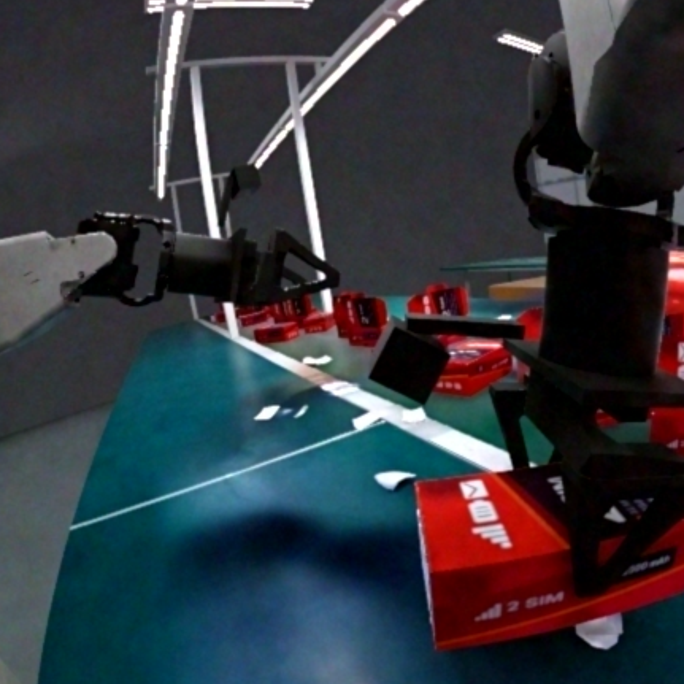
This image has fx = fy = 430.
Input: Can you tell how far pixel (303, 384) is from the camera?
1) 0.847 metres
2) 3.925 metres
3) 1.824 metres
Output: 1)
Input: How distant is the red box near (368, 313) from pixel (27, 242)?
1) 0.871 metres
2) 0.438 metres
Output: 1)
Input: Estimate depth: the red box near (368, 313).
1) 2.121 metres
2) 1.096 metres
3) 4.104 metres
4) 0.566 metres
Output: 2)
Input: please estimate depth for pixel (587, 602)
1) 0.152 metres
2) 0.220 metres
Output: 1)
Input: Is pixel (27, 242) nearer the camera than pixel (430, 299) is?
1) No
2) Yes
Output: 2)
